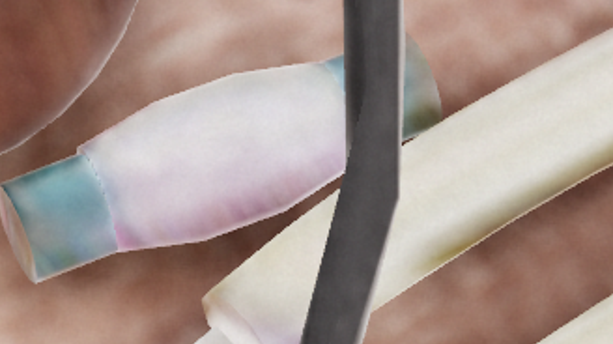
Could you check if the small cylinder at <221, 156> is closer to the camera than 40 inches?
A: Yes B: No
Answer: A
Estimate, in the real 3D scene, the distance from the surface at <146, 268> to the small cylinder at <221, 156>. Use inches. No need to be exact.
Answer: 1 inch
Range to the surface at <146, 268>?
A: 38 inches B: 110 inches C: 22 inches D: 65 inches
Answer: C
